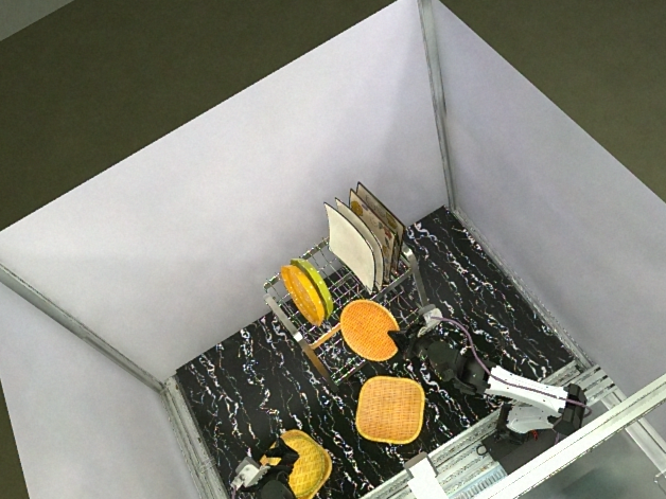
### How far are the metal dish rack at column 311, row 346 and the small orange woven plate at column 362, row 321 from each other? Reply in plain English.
The distance of the metal dish rack at column 311, row 346 from the small orange woven plate at column 362, row 321 is about 0.16 meters.

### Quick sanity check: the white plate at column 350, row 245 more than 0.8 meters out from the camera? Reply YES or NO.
YES

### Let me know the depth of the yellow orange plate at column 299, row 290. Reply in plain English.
The camera is separated from the yellow orange plate at column 299, row 290 by 1.93 meters.

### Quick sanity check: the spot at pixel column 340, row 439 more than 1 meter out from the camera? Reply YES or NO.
YES

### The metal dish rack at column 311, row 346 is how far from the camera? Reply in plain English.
The metal dish rack at column 311, row 346 lies at roughly 1.86 meters from the camera.

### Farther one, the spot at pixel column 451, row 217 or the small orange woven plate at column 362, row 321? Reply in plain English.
Given the spot at pixel column 451, row 217 and the small orange woven plate at column 362, row 321, the farther one from the lens is the spot at pixel column 451, row 217.

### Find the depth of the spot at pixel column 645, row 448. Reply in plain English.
In this image, the depth of the spot at pixel column 645, row 448 is roughly 1.88 meters.

